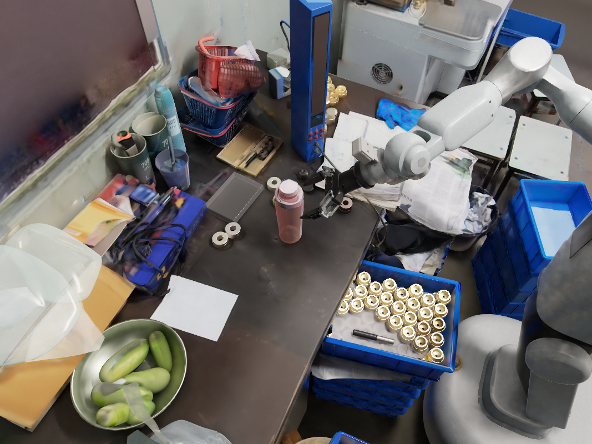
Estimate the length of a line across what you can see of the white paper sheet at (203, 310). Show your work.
True span: about 16.4 cm
Edges: (163, 298), (227, 318)
Apparent span = sqrt((227 - 163)^2 + (318 - 298)^2) = 67 px
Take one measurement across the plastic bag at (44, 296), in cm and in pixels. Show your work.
True span: about 26.9 cm
Edges: (42, 223), (47, 359)
Apparent span = sqrt((47 - 42)^2 + (359 - 223)^2) = 136 px
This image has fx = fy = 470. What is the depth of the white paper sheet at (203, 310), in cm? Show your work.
Distance = focal length * true span / apparent span = 470 * 16.4 / 67 = 115.0 cm
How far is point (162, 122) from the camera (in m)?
1.285
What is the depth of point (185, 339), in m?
1.078
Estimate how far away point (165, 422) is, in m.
0.973
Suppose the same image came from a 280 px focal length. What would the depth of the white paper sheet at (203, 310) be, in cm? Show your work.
Distance = focal length * true span / apparent span = 280 * 16.4 / 67 = 68.5 cm
